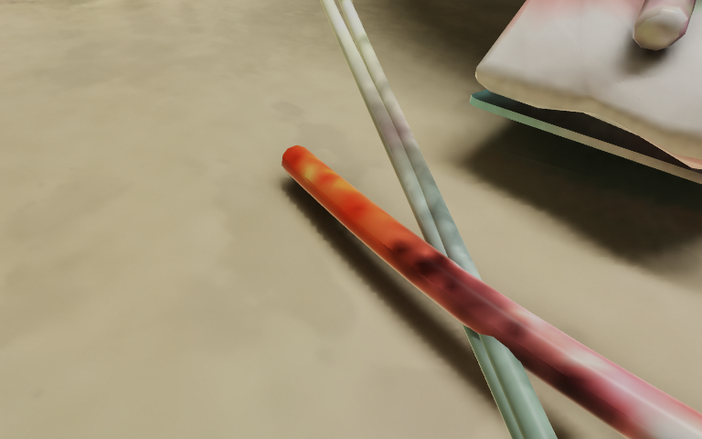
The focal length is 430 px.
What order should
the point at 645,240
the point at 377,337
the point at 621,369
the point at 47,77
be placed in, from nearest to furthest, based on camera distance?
the point at 621,369
the point at 377,337
the point at 645,240
the point at 47,77

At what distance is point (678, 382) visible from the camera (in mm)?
78

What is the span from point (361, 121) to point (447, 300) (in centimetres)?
8.5

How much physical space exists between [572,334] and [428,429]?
0.120 ft

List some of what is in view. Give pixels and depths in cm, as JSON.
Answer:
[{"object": "slender red-orange rod", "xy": [567, 373], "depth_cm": 6.0}, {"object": "thin pale rods", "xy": [432, 204], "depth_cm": 8.7}]

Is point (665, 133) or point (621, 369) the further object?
point (665, 133)

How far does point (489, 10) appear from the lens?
9.69 inches

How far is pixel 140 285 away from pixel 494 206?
8.6 cm

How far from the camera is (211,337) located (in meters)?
0.08

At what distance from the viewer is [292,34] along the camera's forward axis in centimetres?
20.0

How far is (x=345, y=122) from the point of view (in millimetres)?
142

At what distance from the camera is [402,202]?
112 mm

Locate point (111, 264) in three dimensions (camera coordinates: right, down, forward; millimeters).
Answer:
(-51, 10, 91)

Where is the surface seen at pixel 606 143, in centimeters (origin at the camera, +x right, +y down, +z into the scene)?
(6.0, -1.8, 10.0)

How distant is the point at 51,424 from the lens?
66 mm

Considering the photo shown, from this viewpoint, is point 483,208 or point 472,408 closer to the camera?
point 472,408

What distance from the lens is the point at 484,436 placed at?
6.9 cm

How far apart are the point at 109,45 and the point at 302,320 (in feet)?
0.52
